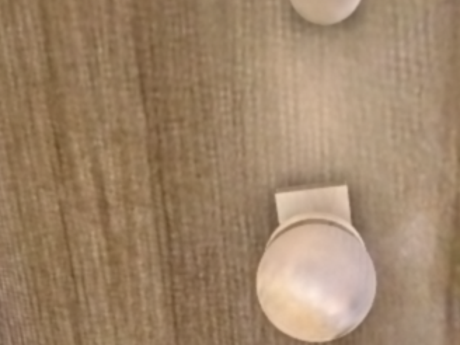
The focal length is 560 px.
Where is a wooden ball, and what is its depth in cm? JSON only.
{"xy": [317, 275], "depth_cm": 18.0}
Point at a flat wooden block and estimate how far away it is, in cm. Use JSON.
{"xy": [286, 209], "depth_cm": 22.4}
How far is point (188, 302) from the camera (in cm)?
25.2
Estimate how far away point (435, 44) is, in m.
0.222
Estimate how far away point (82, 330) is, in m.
0.257
